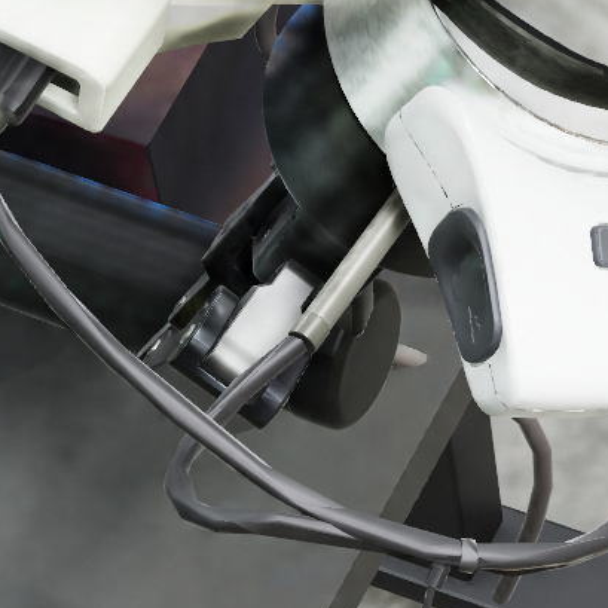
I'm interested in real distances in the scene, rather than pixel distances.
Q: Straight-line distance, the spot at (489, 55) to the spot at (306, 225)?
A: 0.109m.
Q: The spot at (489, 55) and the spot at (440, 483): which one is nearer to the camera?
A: The spot at (489, 55).
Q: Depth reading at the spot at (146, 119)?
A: 1.068m.
